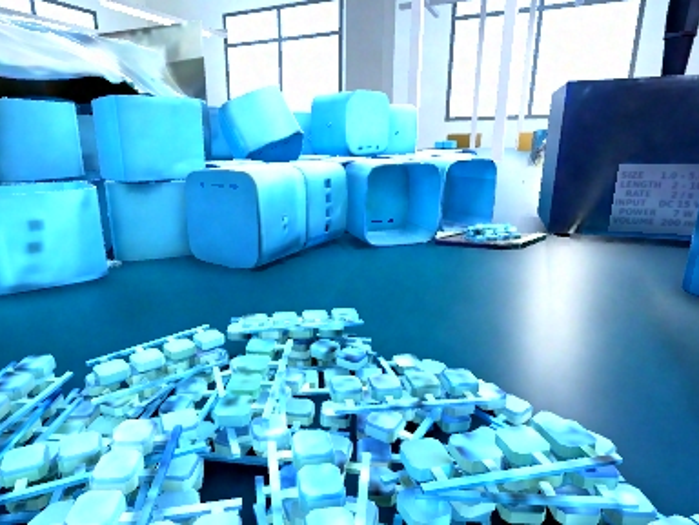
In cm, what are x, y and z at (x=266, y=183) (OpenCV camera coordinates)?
(-6.2, -5.9, 33.0)

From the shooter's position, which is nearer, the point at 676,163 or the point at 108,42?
the point at 676,163

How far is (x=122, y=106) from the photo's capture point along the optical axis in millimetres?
325

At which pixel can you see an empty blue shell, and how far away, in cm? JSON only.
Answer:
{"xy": [405, 197], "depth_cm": 48.2}

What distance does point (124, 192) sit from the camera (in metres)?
0.35

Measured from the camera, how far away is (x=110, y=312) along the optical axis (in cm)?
25.3

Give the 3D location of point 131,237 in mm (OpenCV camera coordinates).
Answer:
(-180, -20, 357)

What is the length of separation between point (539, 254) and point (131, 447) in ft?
1.20

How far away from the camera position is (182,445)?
123mm

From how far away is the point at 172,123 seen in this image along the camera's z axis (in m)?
0.35

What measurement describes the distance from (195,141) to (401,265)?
199 millimetres

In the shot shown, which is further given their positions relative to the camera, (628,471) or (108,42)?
(108,42)

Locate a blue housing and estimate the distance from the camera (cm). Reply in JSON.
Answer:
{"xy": [2, 150], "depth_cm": 33.6}

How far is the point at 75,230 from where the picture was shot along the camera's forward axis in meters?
0.29

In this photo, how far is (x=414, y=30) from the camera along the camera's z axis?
5.831 feet

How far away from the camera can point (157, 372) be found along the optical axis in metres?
0.17

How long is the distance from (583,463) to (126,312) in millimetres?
235

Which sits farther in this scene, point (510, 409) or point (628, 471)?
point (510, 409)

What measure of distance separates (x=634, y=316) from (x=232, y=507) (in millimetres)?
248
